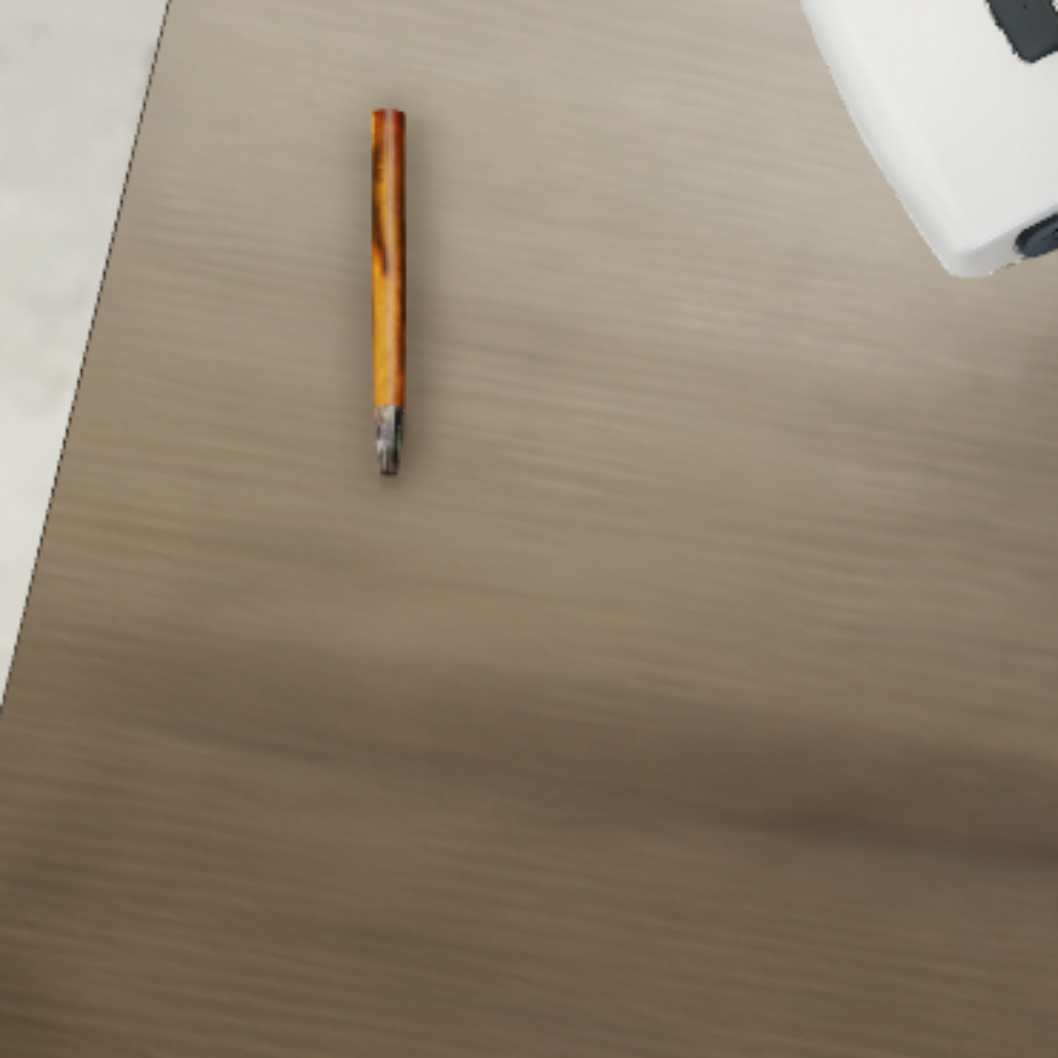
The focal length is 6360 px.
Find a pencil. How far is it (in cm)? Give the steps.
Position in the image: (393, 290)
Edges: (388, 108), (388, 477)
Apparent size = 477 - 108 = 369 px
Physical size ≈ 7.3 cm
Distance = focal length × physical size / apparent size = 6360 × 7.3 / 369 = 125.8 cm
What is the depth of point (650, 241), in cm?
123.9
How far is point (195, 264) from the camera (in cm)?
123.8
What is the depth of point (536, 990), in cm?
120.5
